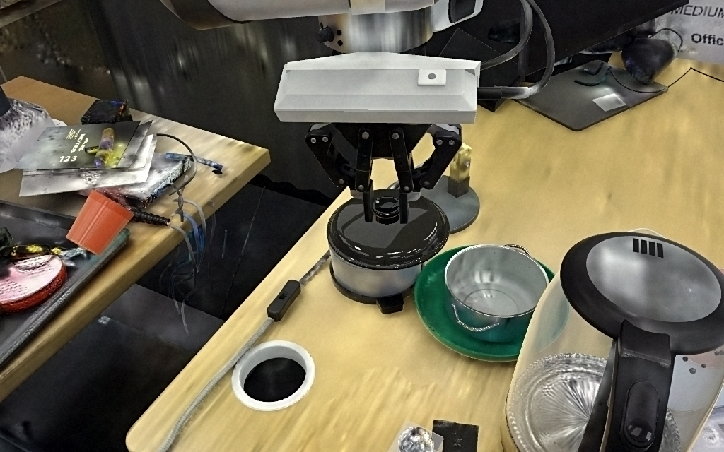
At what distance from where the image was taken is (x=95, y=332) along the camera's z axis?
1615 millimetres

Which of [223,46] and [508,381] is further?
[223,46]

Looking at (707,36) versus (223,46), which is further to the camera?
(223,46)

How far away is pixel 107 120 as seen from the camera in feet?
3.69

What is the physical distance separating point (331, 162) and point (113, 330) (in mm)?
1360

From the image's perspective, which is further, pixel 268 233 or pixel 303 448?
pixel 268 233

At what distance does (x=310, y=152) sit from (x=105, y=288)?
1290 mm

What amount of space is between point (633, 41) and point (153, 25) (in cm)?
164.0

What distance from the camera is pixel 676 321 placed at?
37.1cm

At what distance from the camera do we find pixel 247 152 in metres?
1.15

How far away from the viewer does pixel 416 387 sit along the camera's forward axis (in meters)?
0.61

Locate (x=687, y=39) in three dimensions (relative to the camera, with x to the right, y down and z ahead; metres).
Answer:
(0.752, -0.430, 1.300)

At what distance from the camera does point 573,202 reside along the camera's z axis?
0.86m

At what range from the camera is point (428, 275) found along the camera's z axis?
731 millimetres

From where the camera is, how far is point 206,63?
206.0 centimetres

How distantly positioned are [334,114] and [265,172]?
6.355 ft

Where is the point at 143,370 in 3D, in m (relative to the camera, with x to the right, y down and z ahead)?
(-0.584, 0.387, 1.508)

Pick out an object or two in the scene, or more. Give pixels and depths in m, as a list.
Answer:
- loose sheets [140, 151]: 1.074 m
- silver metal pot [498, 294]: 0.709 m
- red cup [100, 217]: 0.877 m
- red-rimmed disc [39, 276]: 0.840 m
